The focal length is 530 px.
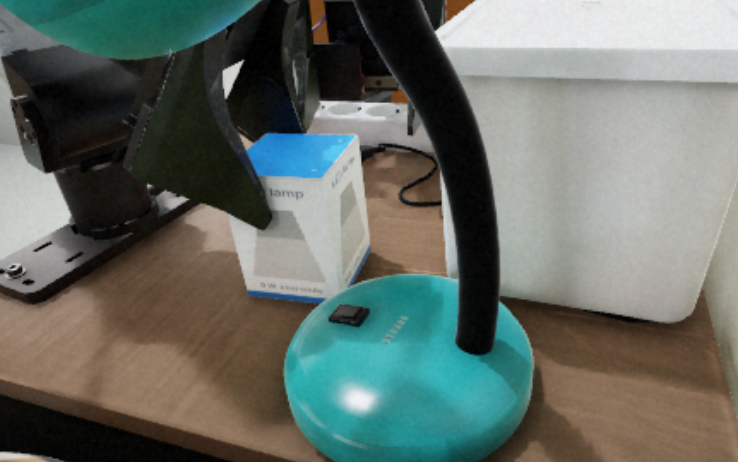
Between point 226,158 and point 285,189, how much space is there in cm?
3.7

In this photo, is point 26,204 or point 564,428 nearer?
point 564,428

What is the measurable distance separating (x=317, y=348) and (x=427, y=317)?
0.061 m

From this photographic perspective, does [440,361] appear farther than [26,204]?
No

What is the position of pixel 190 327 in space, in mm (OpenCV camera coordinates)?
(-115, 62, 349)

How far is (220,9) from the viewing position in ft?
0.538

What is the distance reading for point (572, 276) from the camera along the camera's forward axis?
0.309 meters

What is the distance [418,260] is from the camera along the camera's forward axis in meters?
0.389

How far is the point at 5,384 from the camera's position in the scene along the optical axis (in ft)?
1.069

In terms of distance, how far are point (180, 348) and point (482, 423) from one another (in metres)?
0.192

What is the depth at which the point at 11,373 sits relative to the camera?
0.328 metres

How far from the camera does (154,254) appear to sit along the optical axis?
16.98 inches

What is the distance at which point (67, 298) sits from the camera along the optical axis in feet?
1.279

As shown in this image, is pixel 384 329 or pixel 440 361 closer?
pixel 440 361

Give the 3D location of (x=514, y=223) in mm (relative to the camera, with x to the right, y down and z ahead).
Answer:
(85, -4, 305)

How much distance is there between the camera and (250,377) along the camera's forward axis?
30.7 centimetres

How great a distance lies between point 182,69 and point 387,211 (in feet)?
0.759
